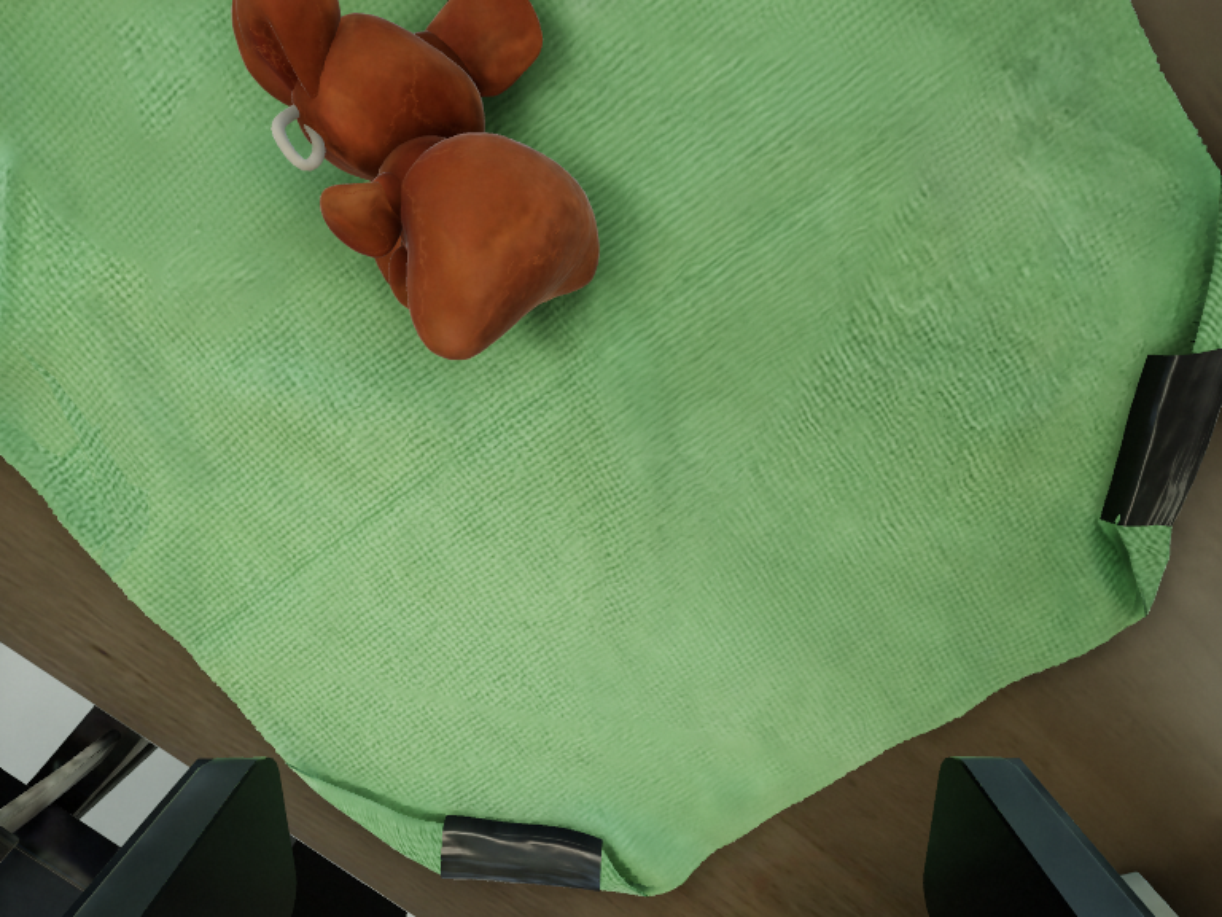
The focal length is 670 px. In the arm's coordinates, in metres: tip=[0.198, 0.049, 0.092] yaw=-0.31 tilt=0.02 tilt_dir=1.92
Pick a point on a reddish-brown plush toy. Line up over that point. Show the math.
Reddish-brown plush toy: pixel (468, 188)
Where the gripper would land: (616, 515)
Error right in the image ≈ -0.028 m
Error up in the image ≈ 0.078 m
Image right, in the arm's axes = (cos(yaw), sin(yaw)) = (cos(-0.31), sin(-0.31)) = (0.952, -0.305)
Image up, in the arm's axes = (-sin(yaw), cos(yaw)) = (0.305, 0.952)
Move = error right × image right + error up × image up = -0.028 × (0.952, -0.305) + 0.078 × (0.305, 0.952) = (-0.003, 0.083) m
Target = tip + move = (0.198, 0.049) + (-0.003, 0.083) = (0.195, 0.132) m
Length of the move = √((-0.003)² + 0.083²) = 0.083 m
Already lined up (within 0.02 m)? 0.083 ≥ 0.02, so no
